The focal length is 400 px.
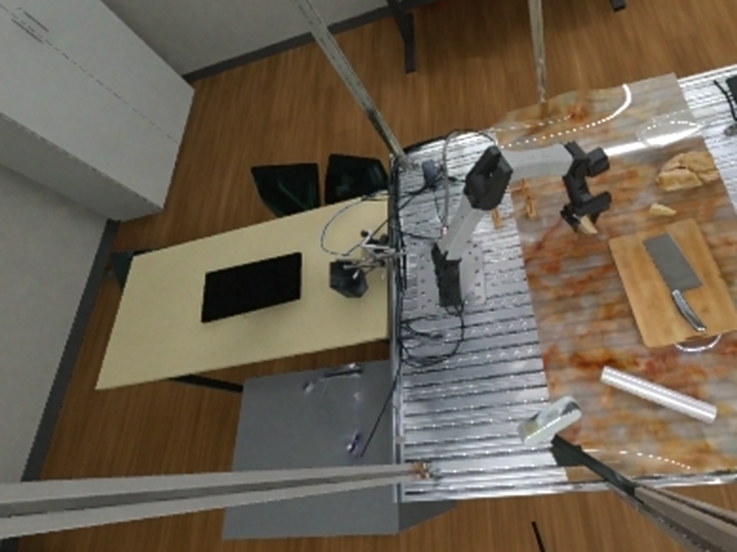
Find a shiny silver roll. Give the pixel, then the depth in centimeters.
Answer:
(631, 386), 84.7 centimeters

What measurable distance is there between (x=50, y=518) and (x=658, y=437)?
1.05 meters

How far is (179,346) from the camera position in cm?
171.5

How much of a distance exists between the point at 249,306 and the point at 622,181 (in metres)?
1.35

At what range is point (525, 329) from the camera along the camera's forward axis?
107.1 cm

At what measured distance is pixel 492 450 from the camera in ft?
3.24

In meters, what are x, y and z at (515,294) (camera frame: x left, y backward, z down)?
(-0.449, -1.124, 0.056)

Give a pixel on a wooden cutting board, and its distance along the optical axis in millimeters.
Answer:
[724,317], 818 millimeters

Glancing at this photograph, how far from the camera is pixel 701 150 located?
1016 mm

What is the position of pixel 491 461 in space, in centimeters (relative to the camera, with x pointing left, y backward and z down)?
(-32.8, -98.0, 48.6)

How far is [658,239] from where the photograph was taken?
963 millimetres

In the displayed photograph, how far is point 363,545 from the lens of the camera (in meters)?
1.77

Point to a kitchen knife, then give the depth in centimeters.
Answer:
[661,257], 94.0 centimeters

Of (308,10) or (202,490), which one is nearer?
(202,490)

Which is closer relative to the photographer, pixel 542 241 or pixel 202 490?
pixel 202 490

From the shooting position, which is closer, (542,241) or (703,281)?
(703,281)

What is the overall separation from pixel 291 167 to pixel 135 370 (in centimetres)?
106.7

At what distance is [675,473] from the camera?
0.74 m

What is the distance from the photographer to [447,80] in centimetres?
269.2

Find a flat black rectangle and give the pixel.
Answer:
(226, 300)

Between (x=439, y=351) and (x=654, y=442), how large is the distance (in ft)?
1.99
